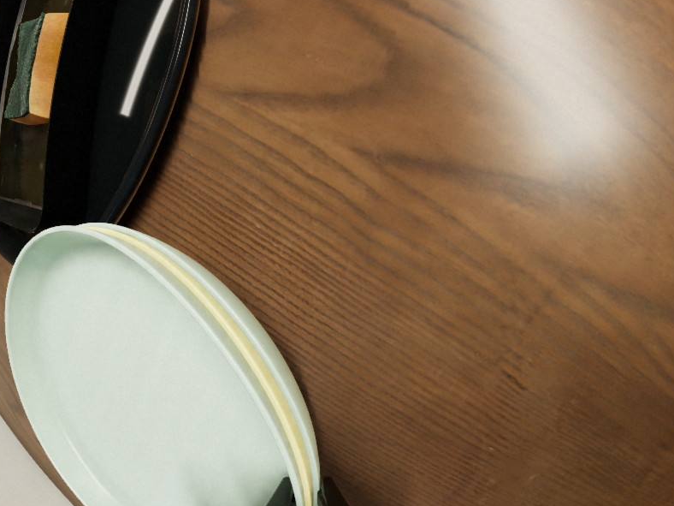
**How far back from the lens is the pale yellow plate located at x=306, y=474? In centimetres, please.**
10.3 cm

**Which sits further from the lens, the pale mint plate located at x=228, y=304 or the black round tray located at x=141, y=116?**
the black round tray

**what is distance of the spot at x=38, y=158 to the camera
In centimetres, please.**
23.5 cm

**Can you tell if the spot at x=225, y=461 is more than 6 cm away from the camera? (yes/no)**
yes

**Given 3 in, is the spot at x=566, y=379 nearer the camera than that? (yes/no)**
no

